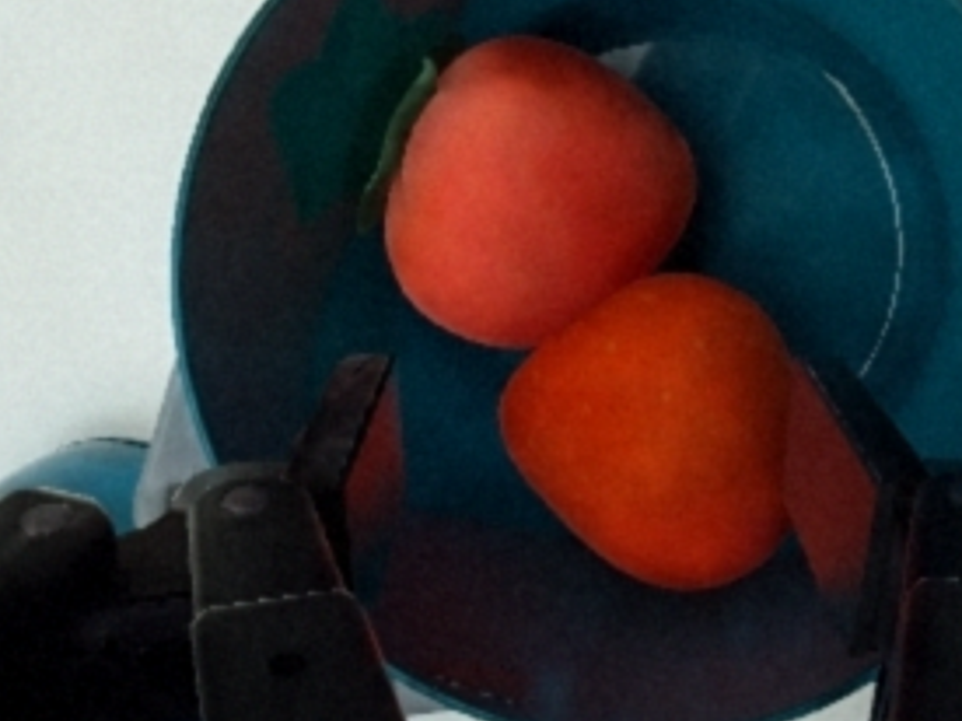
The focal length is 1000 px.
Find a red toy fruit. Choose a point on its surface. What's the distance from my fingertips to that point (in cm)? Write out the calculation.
Where the fingertips would meet: at (593, 415), depth ≈ 13.5 cm
Red toy fruit: at (641, 435), depth ≈ 14.5 cm
Ahead = object depth - fingertip depth = 14.5 - 13.5 = 1.0 cm
Right of the fingertips ≈ 0.8 cm
Down from the fingertips ≈ 0.5 cm
Total distance = √(ahead² + right² + down²) = √(1.0² + 0.8² + 0.5²) = 1.4 cm
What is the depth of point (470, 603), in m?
0.15
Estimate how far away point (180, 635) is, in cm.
8.0
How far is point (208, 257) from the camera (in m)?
0.13
